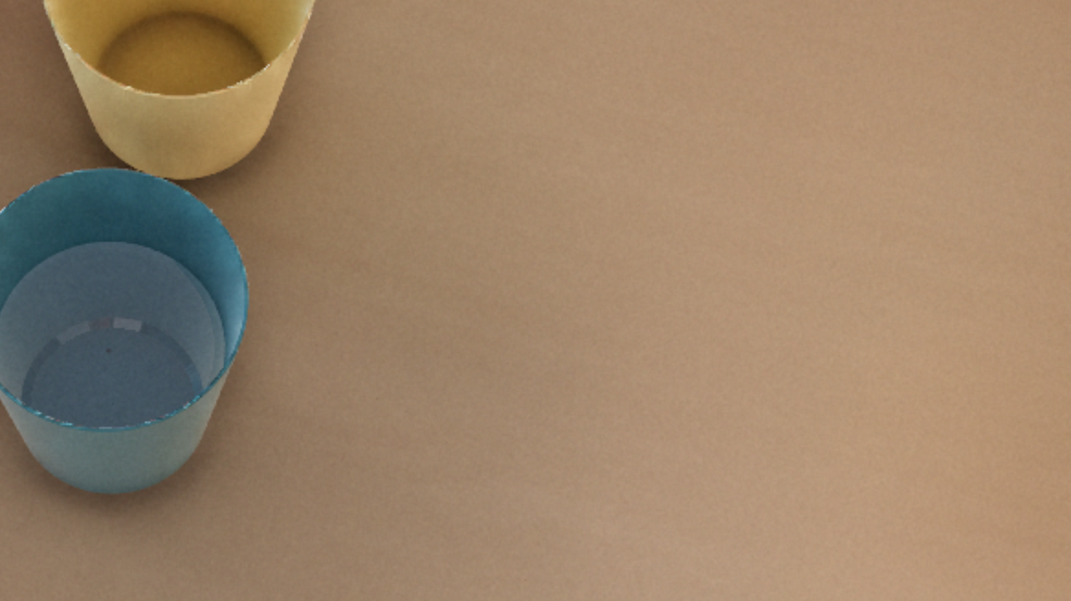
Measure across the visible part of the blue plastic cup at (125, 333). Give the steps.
Real size ≈ 8.8 cm
Edges: (39, 183), (193, 452)
Size in the image = √((193 − 39)² + (452 − 183)²) = 310 px
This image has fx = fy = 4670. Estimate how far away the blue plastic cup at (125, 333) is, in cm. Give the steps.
Distance = focal length × real size ÷ size in the image = 4670 × 8.8 ÷ 310 = 132.6 cm
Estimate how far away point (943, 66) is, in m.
1.372
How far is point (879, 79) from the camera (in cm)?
137.0
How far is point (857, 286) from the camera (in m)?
1.347
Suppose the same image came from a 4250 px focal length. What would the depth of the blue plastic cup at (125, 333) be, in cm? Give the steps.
Distance = focal length × real size ÷ size in the image = 4250 × 8.8 ÷ 310 = 120.6 cm
